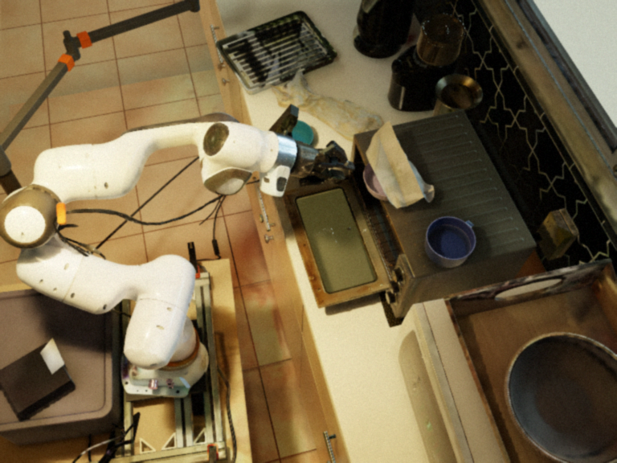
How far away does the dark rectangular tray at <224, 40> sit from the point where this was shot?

Approximately 2.05 m.

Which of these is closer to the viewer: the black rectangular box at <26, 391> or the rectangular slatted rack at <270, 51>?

The black rectangular box is the nearer one.

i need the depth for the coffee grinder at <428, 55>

I'd estimate 1.78 m.

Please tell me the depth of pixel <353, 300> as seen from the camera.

It's 1.64 m away.

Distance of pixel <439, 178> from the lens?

Close to 1.52 m.

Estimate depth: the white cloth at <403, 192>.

1.44 m.

